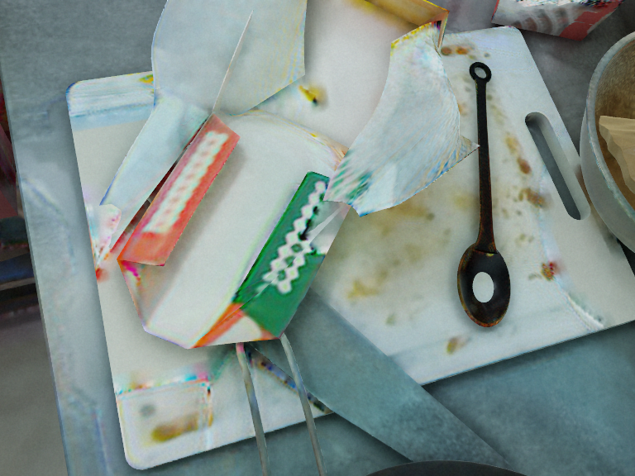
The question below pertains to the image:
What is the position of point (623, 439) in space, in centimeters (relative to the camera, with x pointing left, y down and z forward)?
(-19.8, 13.0, 40.1)

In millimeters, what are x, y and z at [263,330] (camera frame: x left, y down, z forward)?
(30, 52, 356)

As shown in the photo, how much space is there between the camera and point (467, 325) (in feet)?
1.314

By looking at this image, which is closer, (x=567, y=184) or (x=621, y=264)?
(x=621, y=264)

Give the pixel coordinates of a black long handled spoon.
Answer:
[471,258]

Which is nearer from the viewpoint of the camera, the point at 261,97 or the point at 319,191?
the point at 319,191

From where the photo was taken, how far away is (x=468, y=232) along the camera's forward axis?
423mm

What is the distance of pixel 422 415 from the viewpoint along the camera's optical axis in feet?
1.238

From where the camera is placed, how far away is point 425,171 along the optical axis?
35.1cm

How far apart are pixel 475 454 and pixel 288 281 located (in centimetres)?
15.3

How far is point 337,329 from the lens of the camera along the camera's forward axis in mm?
387

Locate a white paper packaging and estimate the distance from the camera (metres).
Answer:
[188, 81], 0.381 metres

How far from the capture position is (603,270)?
427mm

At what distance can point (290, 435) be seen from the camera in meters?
0.375

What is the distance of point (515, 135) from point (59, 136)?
1.035ft

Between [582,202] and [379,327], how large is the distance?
0.604ft

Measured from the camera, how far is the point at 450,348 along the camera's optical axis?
1.293 feet

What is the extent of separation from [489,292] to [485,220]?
0.048 meters

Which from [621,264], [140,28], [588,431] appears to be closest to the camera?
[588,431]
